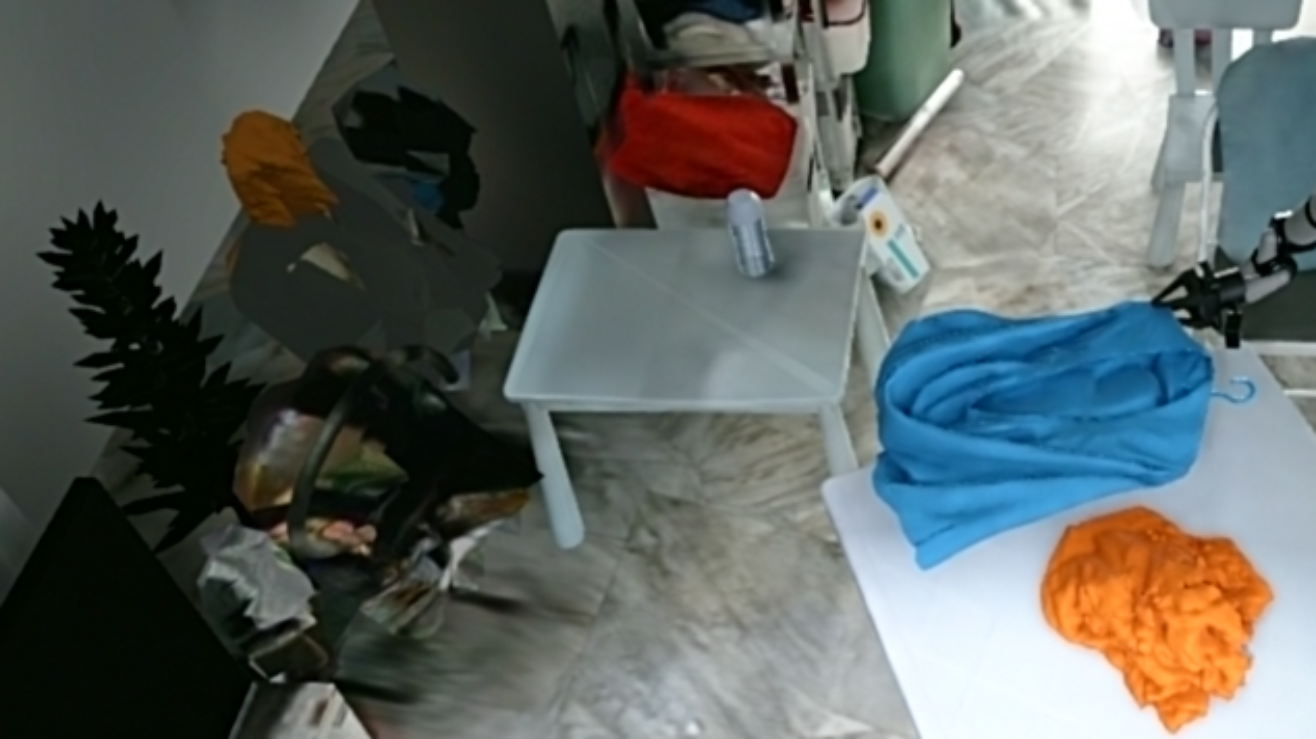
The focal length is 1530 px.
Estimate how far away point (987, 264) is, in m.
3.847
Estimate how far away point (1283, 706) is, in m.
2.097
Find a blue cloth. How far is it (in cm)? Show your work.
Location: (1065, 426)
Endpoints: (878, 460), (1201, 344)
Size in the image = √((1201 - 878)² + (460 - 344)²) = 343 px
Actual size ≈ 52.0 cm
Depth = focal length × actual size / size in the image = 1530 × 52.0 / 343 = 232.0 cm
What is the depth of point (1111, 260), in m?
3.788
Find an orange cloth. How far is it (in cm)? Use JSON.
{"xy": [1165, 596], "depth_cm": 210.8}
